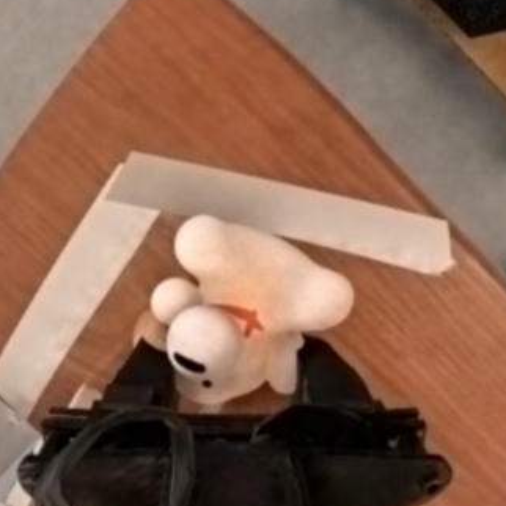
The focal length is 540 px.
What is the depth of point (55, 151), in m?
0.203
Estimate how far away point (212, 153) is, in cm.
20.4
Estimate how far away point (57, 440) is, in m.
0.121
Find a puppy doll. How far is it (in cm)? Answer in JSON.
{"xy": [225, 322], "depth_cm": 14.3}
